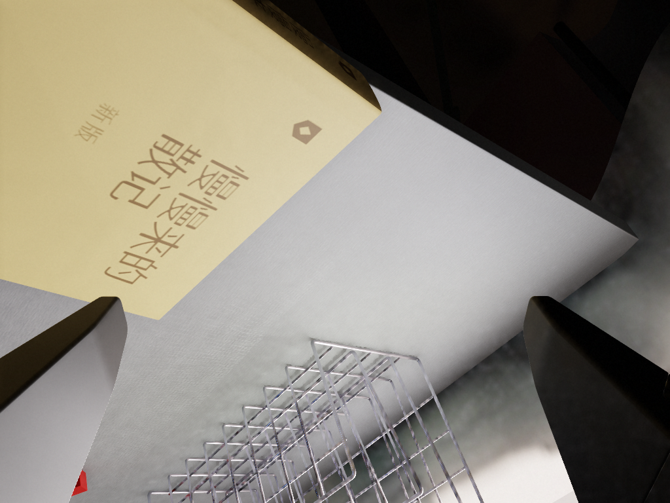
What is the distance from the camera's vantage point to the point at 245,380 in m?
0.494

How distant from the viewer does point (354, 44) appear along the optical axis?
0.723 meters

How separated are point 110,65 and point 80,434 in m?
0.148

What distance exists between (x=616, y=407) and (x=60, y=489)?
96mm

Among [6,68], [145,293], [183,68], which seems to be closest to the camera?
[6,68]

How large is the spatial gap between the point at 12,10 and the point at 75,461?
0.149 m

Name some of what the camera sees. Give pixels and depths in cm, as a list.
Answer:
- wire rack (364, 455): 48.6 cm

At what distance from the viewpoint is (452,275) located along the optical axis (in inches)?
18.64

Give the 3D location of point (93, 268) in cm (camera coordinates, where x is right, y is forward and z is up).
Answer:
(-11.0, 30.5, -0.8)

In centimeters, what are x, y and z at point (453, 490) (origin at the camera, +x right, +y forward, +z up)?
(8.4, 47.1, -16.8)

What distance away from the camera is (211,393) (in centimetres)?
49.3

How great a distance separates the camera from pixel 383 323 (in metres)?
0.495

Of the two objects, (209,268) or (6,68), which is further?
(209,268)

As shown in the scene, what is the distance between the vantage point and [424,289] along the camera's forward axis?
0.476 meters

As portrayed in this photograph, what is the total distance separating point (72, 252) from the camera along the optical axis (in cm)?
29.3

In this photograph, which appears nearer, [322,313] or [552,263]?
[322,313]

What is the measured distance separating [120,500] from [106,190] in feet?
1.340

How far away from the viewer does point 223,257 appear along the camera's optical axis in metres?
0.328
